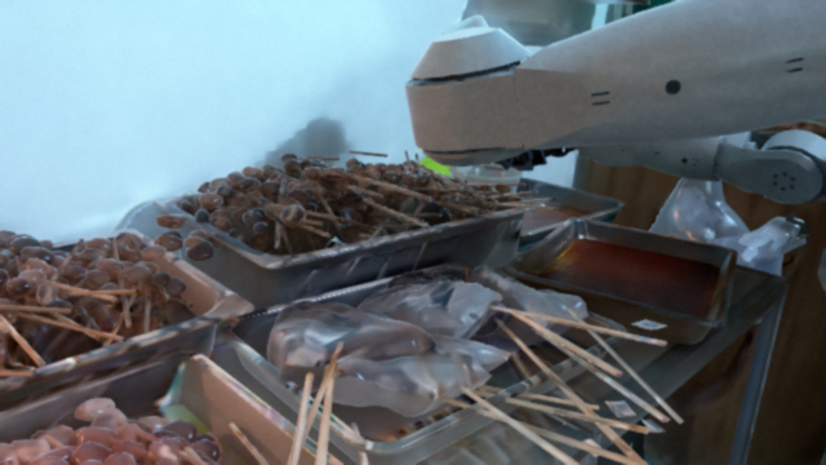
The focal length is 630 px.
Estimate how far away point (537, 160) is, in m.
1.316
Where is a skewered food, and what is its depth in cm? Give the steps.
Position in the image: (107, 412)
Opposite edges: (77, 408), (126, 417)
Size in pixels = √((126 - 77)² + (417 - 408)²) = 50 px
True size ≈ 4.1 cm
Depth = focal length · true size / size in pixels = 630 · 4.1 / 50 = 51.7 cm
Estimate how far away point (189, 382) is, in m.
0.583
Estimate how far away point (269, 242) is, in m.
0.916
